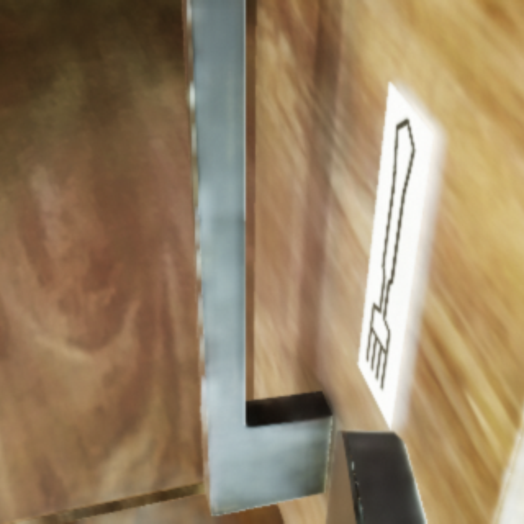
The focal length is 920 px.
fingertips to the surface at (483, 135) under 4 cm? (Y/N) N
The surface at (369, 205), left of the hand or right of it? right
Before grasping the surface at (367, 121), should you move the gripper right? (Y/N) Y
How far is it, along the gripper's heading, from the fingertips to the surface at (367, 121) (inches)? 3.7 in
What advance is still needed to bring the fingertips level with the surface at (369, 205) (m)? 0.090 m
